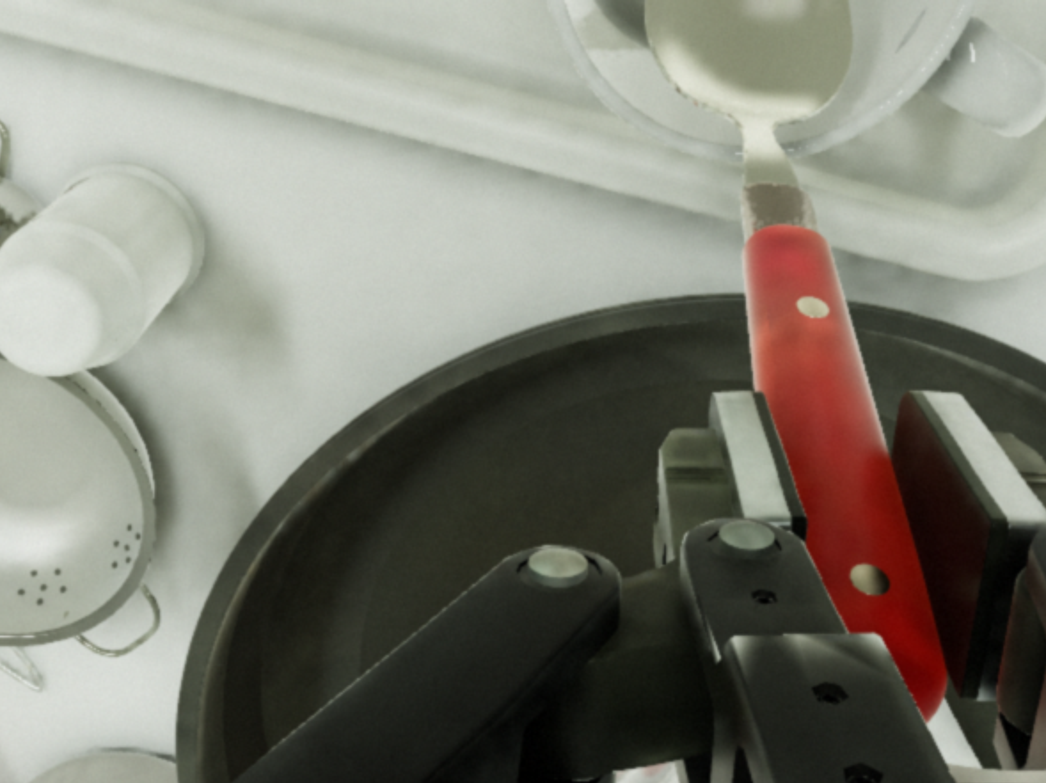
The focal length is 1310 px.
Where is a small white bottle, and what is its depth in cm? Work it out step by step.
Pixel: (146, 238)
Endpoints: (51, 202), (161, 308)
Size in pixels = √((161 - 51)² + (308 - 202)²) = 153 px
True size ≈ 3.8 cm
Distance = focal length · true size / size in pixels = 1310 · 3.8 / 153 = 32.5 cm
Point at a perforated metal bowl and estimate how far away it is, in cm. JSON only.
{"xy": [39, 498], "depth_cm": 39.9}
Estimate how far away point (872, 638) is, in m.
0.102
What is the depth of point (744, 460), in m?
0.145
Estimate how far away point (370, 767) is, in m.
0.096
